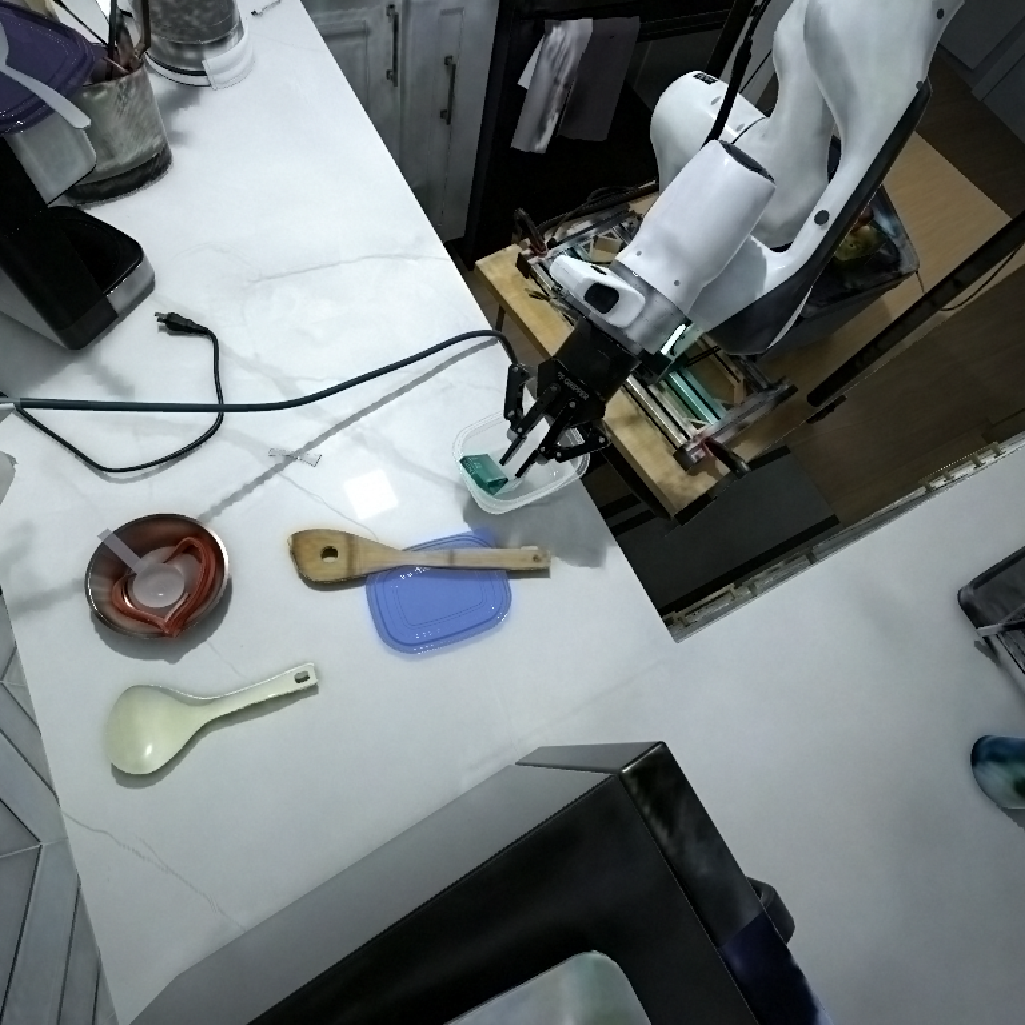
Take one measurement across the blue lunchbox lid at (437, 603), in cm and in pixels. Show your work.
Real size ≈ 16.1 cm
Endpoints: (372, 619), (509, 586)
Apparent size = sqrt((509 - 372)^2 + (619 - 586)^2) = 141 px
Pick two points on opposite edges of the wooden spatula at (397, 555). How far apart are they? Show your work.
Real size ≈ 29.2 cm
Endpoints: (293, 555), (549, 555)
Apparent size = 549 - 293 = 256 px
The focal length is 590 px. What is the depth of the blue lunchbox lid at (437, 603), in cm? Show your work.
Depth = focal length * real size / apparent size = 590 * 16.1 / 141 = 67.4 cm
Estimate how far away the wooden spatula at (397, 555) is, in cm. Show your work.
Depth = focal length * real size / apparent size = 590 * 29.2 / 256 = 67.3 cm
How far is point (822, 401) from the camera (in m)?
1.097
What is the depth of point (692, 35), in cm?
158.3
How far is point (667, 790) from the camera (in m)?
0.326
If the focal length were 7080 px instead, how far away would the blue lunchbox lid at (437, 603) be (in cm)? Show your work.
Depth = focal length * real size / apparent size = 7080 * 16.1 / 141 = 808.4 cm
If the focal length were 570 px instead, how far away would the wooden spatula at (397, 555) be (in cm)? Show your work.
Depth = focal length * real size / apparent size = 570 * 29.2 / 256 = 65.0 cm
